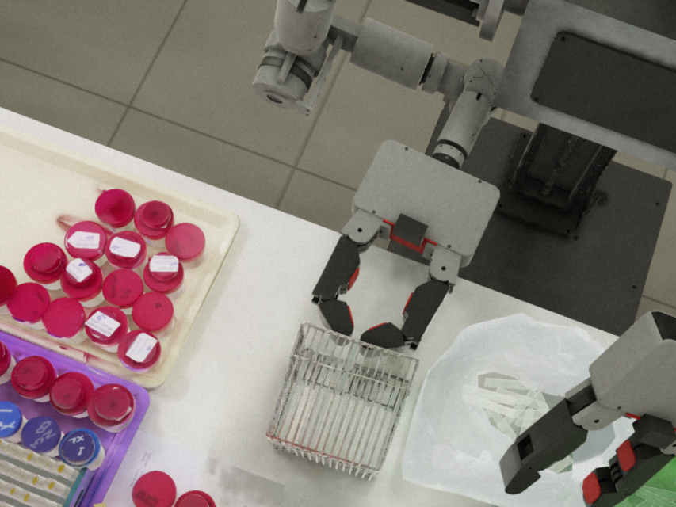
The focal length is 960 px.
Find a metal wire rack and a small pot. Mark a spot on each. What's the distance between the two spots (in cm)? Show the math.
Metal wire rack: pixel (282, 400), depth ≈ 116.7 cm
Small pot: pixel (162, 261), depth ≈ 128.6 cm
Difference in the image plane ≈ 24.3 cm
Depth difference = 128.6 − 116.7 = 11.9 cm
Straight-line distance = √(difference in the image plane² + depth difference²) = √(24.3² + 11.9²) = 27.1 cm
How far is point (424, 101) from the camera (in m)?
2.530
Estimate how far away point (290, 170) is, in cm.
242.4
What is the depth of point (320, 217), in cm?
238.8
